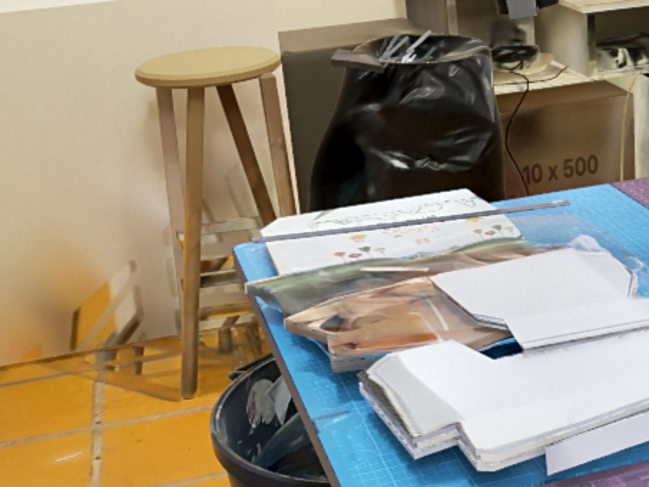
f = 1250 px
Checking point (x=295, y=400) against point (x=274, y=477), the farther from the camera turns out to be point (x=274, y=477).
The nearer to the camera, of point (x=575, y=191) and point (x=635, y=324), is point (x=635, y=324).
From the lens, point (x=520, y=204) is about 1.425 meters away.
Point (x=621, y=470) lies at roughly 0.853 meters from the camera.
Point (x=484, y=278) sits 1.044 meters from the camera.
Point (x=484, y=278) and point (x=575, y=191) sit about 0.445 meters from each other.
